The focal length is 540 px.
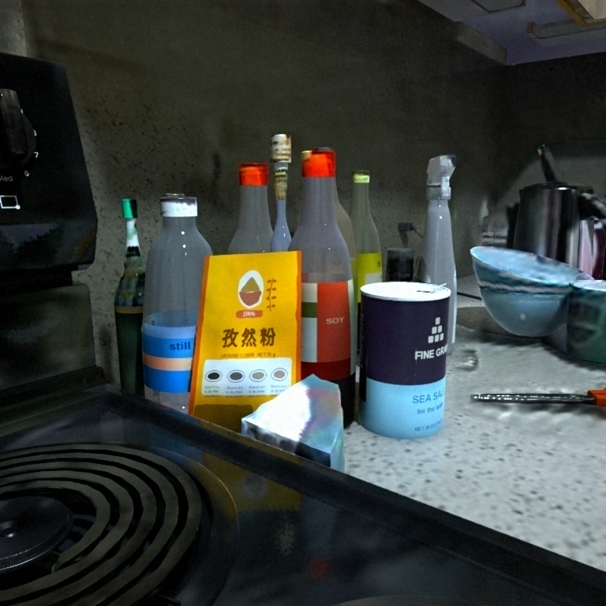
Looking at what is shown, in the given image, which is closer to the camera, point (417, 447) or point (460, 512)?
point (460, 512)

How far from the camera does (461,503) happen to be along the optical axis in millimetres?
408

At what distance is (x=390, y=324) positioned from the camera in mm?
496

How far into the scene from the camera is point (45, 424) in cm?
43.9

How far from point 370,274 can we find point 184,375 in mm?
365

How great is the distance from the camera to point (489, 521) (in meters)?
0.39

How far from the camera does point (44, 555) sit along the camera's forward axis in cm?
26.7

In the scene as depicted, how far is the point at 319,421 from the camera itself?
0.40m

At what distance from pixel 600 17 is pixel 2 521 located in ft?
4.44

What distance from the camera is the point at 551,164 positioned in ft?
3.85

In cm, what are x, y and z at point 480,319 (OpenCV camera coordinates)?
(32.7, 3.0, 99.9)

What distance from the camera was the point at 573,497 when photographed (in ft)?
1.36

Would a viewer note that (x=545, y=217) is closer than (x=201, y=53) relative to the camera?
No

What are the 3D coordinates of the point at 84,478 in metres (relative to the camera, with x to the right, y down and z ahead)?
(-0.132, 0.106, 0.328)

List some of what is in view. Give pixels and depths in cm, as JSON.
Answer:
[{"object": "salt canister", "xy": [386, 400], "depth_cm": 51.2}, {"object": "light blue bowl", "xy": [523, 271], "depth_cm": 96.8}, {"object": "spray bottle", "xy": [441, 263], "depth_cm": 74.6}]

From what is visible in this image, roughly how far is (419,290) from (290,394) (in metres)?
0.17

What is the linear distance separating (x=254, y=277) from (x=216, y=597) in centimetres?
29.0
